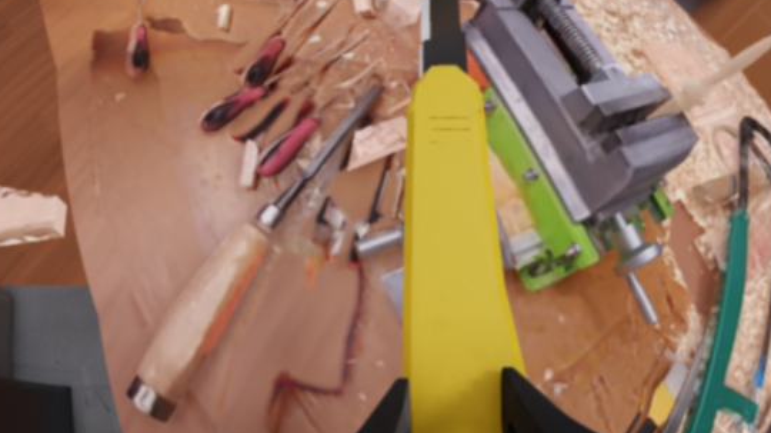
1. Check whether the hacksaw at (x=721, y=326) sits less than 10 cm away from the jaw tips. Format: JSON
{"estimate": false}
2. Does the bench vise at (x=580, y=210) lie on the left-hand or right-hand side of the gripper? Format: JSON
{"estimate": "right"}
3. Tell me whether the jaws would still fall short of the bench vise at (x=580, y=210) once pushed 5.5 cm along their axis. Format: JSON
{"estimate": true}
